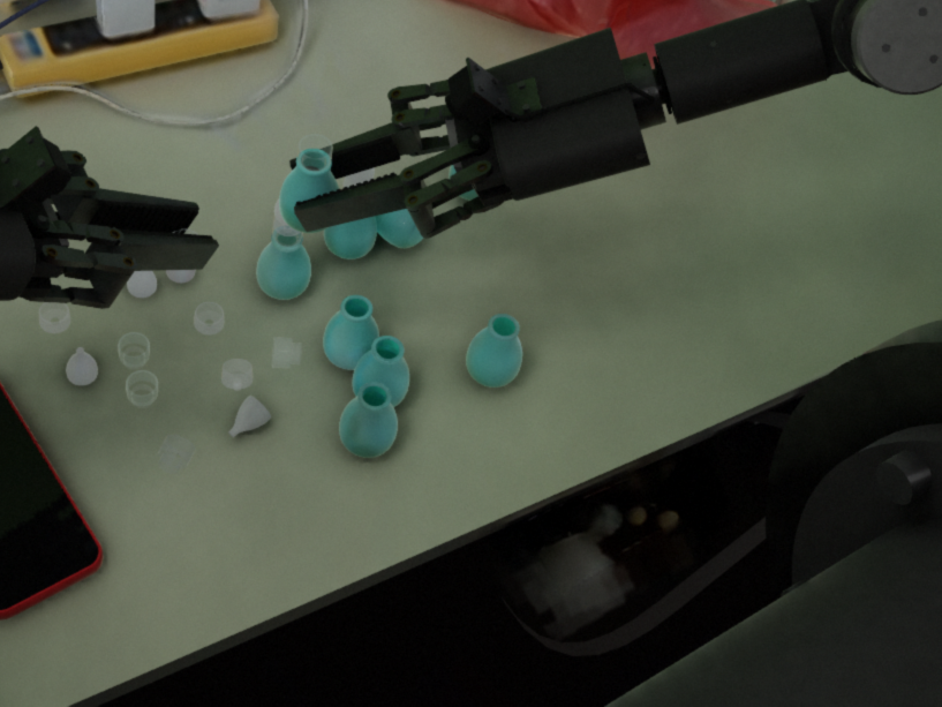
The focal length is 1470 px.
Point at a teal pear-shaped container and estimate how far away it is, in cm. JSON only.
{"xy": [371, 420], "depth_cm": 90.4}
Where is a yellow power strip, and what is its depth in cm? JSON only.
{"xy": [52, 45], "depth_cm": 107.2}
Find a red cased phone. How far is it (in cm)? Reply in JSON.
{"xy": [21, 529], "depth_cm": 86.2}
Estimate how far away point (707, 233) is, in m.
1.089
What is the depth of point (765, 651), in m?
0.279
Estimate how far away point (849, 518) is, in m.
0.336
